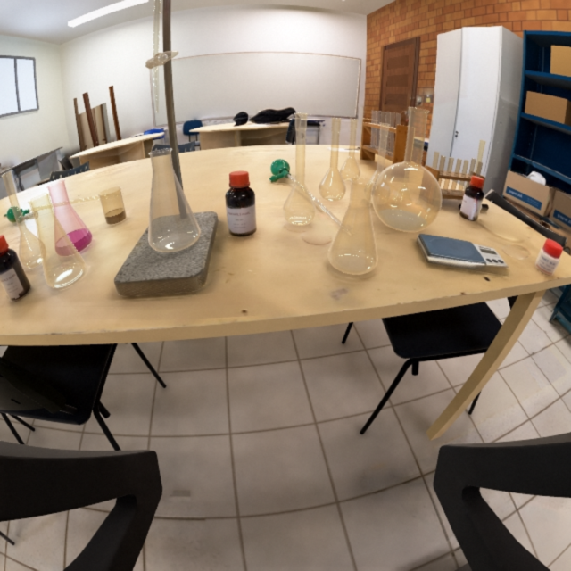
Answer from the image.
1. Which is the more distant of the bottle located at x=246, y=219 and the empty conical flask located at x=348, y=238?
It's the bottle.
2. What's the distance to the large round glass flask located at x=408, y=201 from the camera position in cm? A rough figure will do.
Roughly 40 cm.
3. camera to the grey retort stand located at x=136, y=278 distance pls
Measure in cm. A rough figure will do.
It's roughly 31 cm from the lens.
